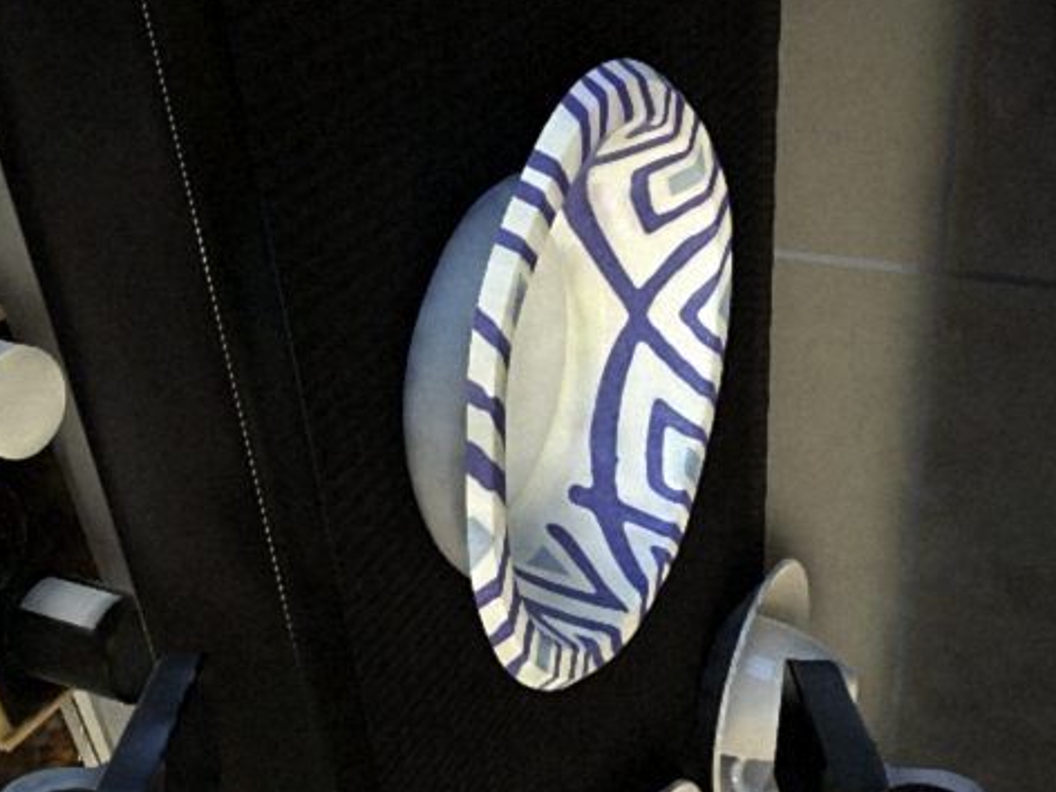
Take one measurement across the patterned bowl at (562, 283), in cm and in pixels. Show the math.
True span ≈ 14.0 cm
Edge pixels: (494, 651), (641, 62)
Span in pixels = √((641 − 494)² + (651 − 62)²) = 607 px
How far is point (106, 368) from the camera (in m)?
0.274
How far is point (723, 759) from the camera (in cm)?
61.4
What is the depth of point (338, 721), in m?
0.320
